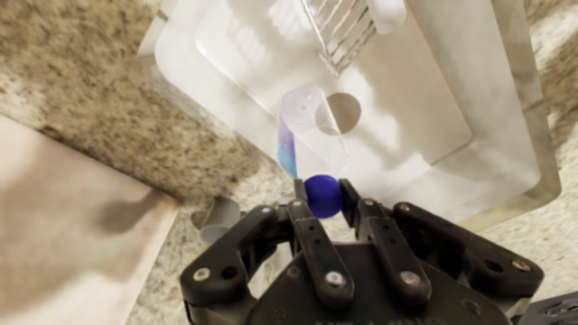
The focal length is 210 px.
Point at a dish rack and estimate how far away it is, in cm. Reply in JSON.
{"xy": [303, 3], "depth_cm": 22.0}
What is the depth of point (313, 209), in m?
0.153
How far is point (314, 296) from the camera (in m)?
0.070
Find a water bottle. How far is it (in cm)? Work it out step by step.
Pixel: (304, 134)
Edge pixels: (277, 150), (336, 125)
Apparent size = √((336 - 277)² + (150 - 125)²) = 64 px
Real size ≈ 5.8 cm
Distance from the camera = focal length × real size / apparent size = 210 × 5.8 / 64 = 19.0 cm
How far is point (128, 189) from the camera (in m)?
0.297
